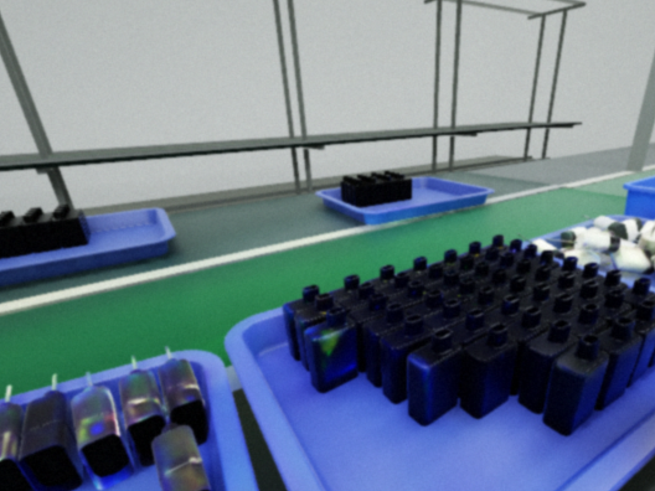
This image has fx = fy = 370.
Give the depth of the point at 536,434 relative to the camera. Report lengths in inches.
about 9.6 in
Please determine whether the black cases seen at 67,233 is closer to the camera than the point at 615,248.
no
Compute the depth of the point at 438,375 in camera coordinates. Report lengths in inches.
about 10.1 in
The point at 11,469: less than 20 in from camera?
yes
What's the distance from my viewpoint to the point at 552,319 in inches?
about 11.4 in
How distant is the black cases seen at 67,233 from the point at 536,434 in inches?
about 34.2 in
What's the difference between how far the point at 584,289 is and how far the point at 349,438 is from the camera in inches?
about 1.9 in
